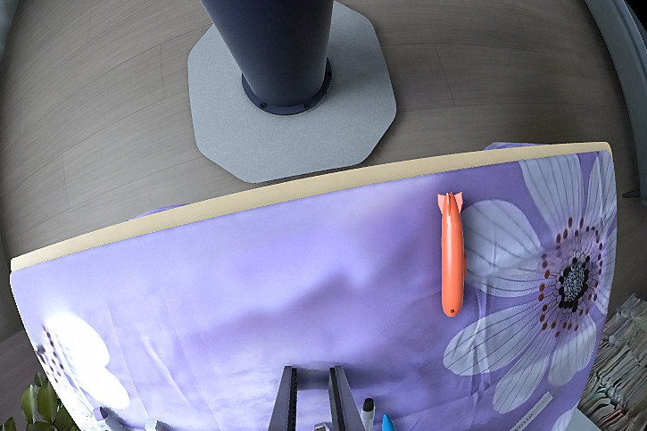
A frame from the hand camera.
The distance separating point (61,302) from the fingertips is 0.207 m.
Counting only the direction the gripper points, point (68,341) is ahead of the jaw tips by 0.008 m.
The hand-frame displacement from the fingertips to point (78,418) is 0.255 m to the left, 0.116 m down and 0.012 m forward.
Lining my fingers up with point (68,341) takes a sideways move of 0.210 m to the left.
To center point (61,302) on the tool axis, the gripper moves 0.204 m to the left and 0.034 m up.
